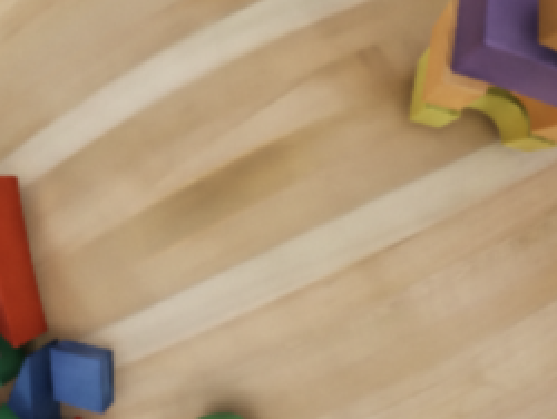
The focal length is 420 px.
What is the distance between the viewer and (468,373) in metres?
0.23

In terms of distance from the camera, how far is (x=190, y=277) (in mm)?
237

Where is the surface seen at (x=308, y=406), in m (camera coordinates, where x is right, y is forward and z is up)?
(0.018, 0.234, -0.118)

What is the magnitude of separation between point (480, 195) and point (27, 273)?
0.918ft

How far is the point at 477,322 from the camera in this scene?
224 mm

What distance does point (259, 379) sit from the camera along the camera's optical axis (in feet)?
0.78

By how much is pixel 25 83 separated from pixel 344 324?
256 millimetres

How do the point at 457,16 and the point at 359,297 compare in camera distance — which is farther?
the point at 359,297

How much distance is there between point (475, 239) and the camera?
223mm

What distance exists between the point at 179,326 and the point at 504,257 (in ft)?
0.64

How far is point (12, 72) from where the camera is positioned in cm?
24.3

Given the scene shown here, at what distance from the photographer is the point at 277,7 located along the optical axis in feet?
0.74

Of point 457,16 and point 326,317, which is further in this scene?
point 326,317

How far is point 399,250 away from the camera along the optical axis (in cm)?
22.7

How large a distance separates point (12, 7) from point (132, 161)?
0.16 metres

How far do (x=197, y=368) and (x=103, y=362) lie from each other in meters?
0.06

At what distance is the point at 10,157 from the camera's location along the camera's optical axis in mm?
245

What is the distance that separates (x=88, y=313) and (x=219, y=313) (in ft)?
0.29

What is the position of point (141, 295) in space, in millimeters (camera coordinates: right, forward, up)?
(-82, 240, -50)

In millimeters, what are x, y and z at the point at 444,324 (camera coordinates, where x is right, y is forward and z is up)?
(96, 226, -65)
